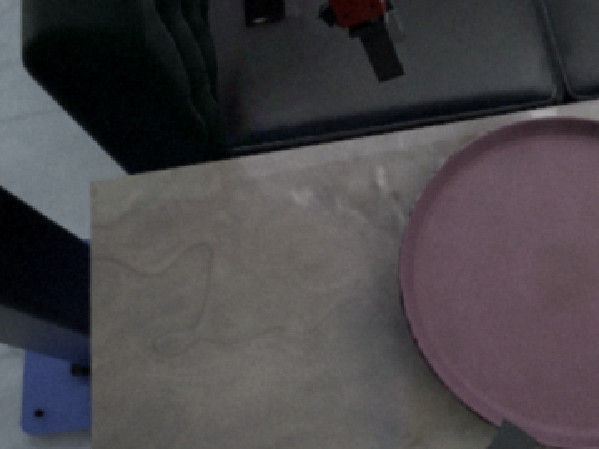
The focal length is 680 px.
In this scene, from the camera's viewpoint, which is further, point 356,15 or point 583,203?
point 583,203

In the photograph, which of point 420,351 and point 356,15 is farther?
point 420,351

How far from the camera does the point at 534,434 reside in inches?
25.29

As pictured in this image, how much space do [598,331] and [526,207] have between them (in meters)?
0.149

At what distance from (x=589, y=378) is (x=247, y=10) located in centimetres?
87.4

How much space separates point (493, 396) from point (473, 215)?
0.191m

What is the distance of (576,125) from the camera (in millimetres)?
734

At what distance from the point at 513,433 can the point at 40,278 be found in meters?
0.779

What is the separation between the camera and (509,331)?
686 mm

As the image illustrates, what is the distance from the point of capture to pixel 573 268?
2.282ft

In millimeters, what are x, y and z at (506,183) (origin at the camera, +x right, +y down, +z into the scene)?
(229, -45, 736)

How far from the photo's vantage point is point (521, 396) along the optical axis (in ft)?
2.180

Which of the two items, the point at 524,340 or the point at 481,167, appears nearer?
the point at 524,340

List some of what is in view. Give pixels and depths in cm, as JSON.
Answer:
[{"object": "purple round dish", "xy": [576, 325], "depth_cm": 67.7}]

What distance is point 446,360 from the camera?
0.686 metres

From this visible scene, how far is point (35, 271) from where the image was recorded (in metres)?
1.038

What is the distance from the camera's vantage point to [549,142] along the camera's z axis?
29.26 inches

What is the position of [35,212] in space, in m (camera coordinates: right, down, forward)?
(-0.396, -0.019, 1.060)
